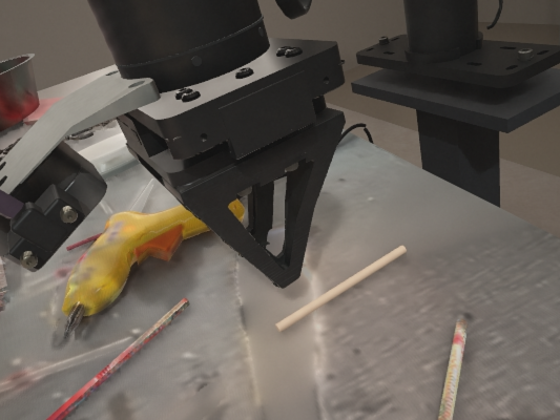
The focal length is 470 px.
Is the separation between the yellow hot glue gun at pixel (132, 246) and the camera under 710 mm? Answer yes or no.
Yes.
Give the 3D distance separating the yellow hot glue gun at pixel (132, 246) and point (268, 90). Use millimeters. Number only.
223
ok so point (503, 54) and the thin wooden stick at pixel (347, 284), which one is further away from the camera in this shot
point (503, 54)
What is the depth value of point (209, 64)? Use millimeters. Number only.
154
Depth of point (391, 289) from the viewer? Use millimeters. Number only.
255
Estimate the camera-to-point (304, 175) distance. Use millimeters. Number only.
187
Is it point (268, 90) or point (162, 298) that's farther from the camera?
point (162, 298)
